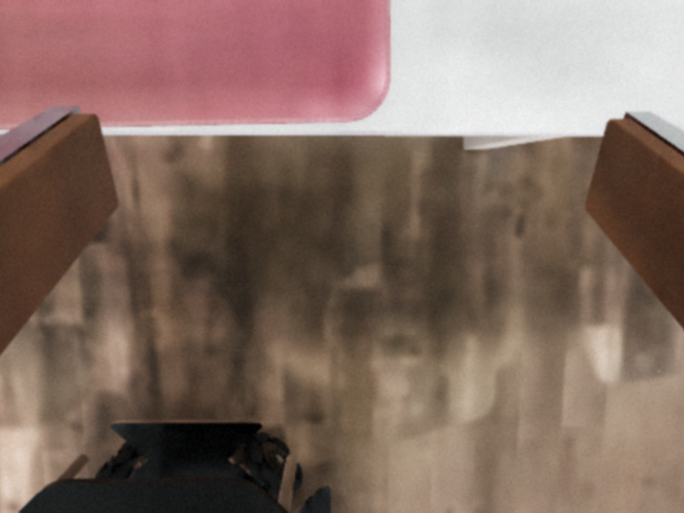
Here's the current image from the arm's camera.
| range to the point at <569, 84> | 11.3 inches |
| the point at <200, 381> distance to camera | 43.4 inches |
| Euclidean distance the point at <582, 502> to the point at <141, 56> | 48.5 inches |
